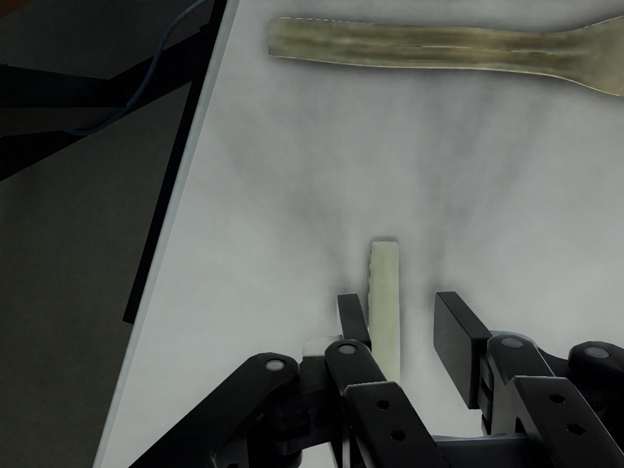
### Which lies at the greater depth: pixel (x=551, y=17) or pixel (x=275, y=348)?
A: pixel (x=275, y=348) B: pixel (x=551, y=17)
A

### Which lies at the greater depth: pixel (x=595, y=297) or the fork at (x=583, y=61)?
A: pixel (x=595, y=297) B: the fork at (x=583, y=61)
A

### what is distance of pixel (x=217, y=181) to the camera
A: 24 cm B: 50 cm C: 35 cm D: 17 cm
D

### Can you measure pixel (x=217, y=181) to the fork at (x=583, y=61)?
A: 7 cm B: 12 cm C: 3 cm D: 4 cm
B

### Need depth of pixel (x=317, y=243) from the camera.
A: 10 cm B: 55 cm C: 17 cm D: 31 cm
C

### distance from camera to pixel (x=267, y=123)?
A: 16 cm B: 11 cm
A

